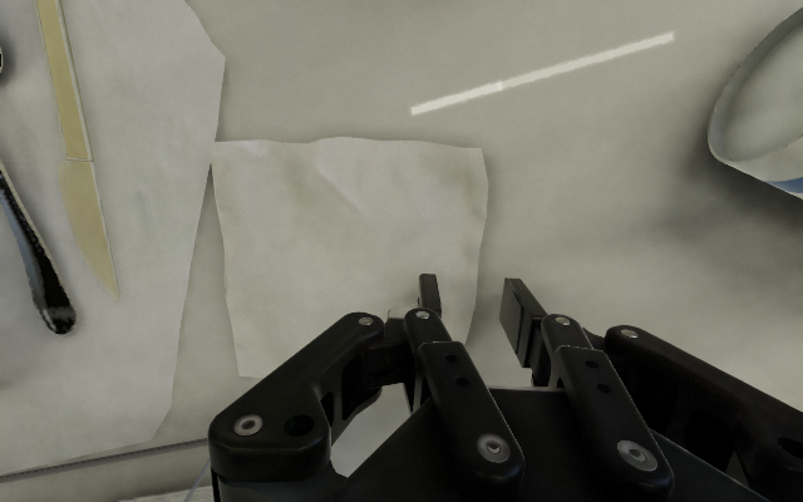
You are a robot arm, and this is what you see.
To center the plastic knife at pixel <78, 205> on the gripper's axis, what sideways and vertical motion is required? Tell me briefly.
Shift 7.0in to the left and 1.5in up.
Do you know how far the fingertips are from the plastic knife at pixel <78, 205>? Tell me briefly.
About 7.2in from the plastic knife.
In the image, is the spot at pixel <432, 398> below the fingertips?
Yes.
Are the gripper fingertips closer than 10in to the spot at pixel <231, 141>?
Yes.
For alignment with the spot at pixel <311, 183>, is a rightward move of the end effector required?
No.
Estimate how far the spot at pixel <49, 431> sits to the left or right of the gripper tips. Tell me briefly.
9.2in to the left, more or less.
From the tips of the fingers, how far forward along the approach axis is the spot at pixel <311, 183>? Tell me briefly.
0.5in from the fingertips.
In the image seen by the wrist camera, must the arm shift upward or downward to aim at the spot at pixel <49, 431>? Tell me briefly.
Go down to aim at the spot at pixel <49, 431>.
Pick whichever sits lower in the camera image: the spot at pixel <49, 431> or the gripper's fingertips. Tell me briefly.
The spot at pixel <49, 431> is lower in the camera image.
